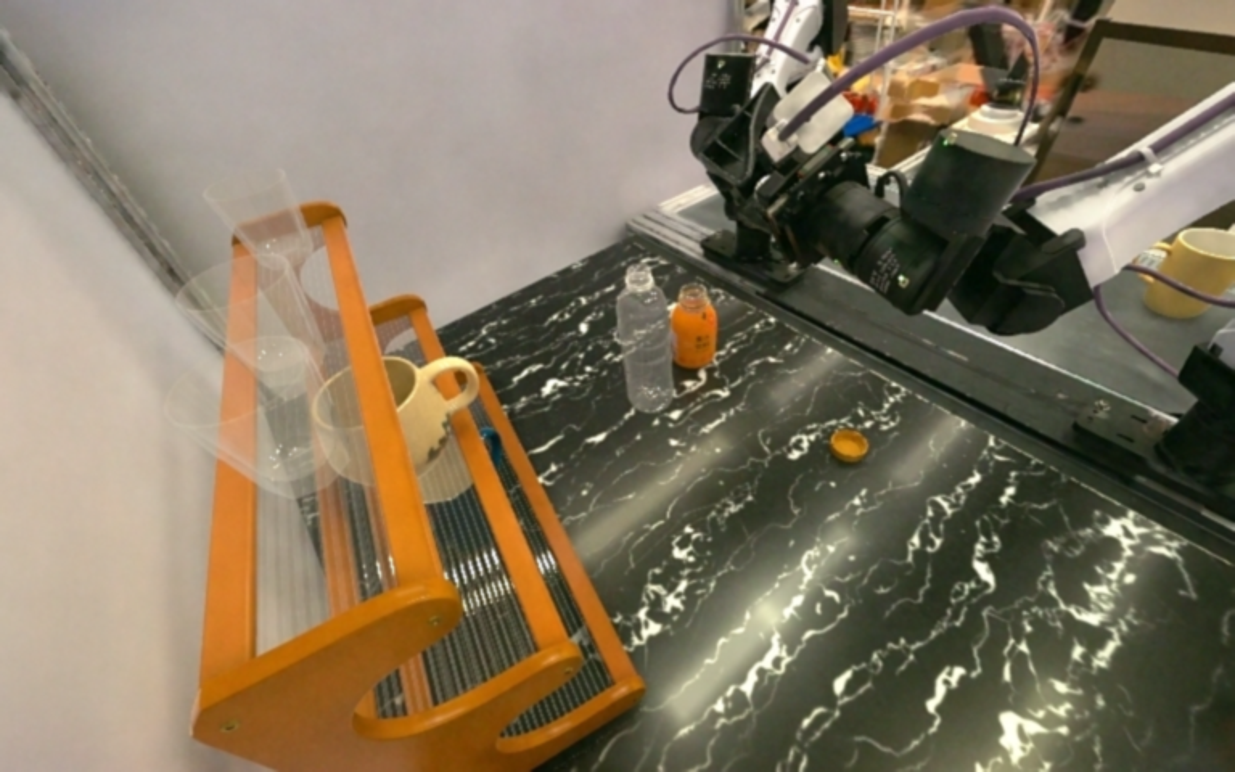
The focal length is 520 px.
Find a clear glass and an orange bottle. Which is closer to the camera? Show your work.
Clear glass: pixel (267, 414), depth ≈ 24.2 cm
Orange bottle: pixel (692, 327), depth ≈ 71.0 cm
Comparison: 24.2 < 71.0
Answer: clear glass
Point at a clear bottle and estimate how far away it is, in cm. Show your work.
Location: (647, 327)
Opposite edges: (619, 340), (670, 336)
Span in pixels = √((670 - 619)² + (340 - 336)²) = 51 px
Physical span ≈ 6.2 cm
Distance = focal length × physical span / span in pixels = 520 × 6.2 / 51 = 63.2 cm
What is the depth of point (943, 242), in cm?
35.2
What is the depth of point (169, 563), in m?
0.30
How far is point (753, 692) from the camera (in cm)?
45.9
